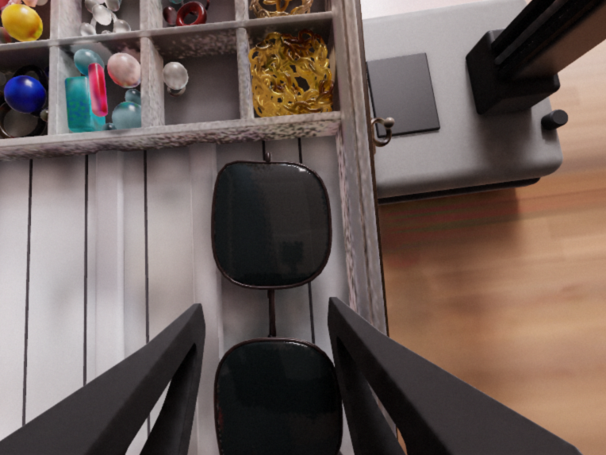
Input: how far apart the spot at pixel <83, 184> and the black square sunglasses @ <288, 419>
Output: approx 14.6 cm
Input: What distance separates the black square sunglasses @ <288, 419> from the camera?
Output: About 11.2 cm from the camera.
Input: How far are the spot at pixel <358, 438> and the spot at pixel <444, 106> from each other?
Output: 81.5 cm or so.
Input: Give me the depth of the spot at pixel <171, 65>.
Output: The depth is 13.5 cm.
